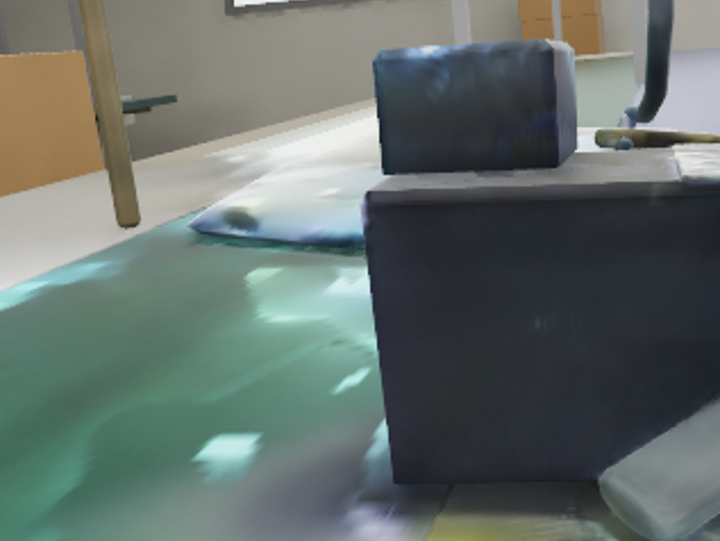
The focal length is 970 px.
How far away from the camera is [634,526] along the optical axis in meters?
0.252

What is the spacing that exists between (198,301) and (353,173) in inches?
13.25

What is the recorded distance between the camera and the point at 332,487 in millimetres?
349

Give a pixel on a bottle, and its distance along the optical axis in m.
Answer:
(700, 469), 0.245 m

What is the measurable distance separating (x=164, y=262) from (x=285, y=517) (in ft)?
1.606

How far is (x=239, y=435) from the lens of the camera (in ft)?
1.347

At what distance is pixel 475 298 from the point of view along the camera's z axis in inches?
12.34

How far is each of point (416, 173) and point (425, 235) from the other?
1.73 inches

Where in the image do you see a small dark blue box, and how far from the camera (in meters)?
(487, 98), 0.335 meters

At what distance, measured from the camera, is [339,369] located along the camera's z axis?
0.477m

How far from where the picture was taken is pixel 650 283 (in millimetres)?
297

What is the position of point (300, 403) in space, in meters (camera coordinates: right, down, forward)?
(-0.025, 0.059, 0.438)

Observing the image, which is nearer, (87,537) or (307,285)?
(87,537)

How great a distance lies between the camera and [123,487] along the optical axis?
37.5 centimetres

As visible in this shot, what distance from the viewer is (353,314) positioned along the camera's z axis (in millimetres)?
572

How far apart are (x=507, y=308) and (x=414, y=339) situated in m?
0.033

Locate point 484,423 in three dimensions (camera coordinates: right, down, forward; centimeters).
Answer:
(4.2, 5.1, 32.3)

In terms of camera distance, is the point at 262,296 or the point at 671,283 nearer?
the point at 671,283

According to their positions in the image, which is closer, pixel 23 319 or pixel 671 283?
pixel 671 283
